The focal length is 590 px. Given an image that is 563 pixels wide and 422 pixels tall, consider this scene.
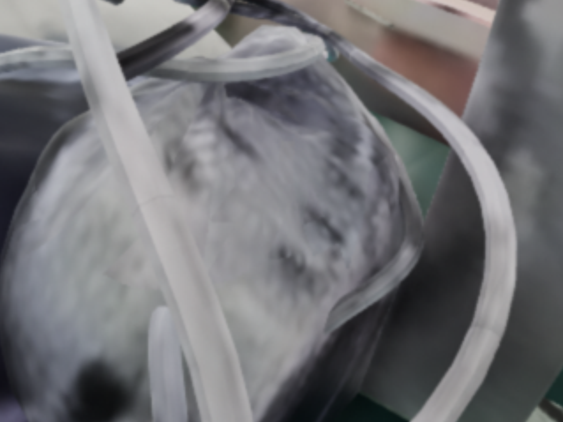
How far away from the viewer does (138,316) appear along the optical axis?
0.084 metres

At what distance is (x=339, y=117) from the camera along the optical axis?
0.452 ft

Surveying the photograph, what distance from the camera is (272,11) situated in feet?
0.599

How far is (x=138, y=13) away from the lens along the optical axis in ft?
1.026

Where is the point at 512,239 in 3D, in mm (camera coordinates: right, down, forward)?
(33, 4, 78)

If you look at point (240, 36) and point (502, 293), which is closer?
point (502, 293)

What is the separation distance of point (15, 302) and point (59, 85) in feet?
0.442

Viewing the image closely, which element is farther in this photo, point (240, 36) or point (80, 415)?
point (240, 36)

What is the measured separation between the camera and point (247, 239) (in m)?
0.095

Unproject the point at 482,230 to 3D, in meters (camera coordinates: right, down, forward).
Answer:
(0.042, 0.004, 0.119)

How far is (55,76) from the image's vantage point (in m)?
0.211

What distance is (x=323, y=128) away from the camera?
0.132m

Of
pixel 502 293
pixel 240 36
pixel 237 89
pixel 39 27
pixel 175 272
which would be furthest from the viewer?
pixel 240 36

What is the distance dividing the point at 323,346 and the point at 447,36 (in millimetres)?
270

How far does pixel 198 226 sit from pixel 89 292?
20 millimetres

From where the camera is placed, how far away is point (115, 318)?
0.084 meters

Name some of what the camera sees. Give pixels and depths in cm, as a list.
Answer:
- light grey cable (489, 332): 6.9 cm

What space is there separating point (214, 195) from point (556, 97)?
0.067 m
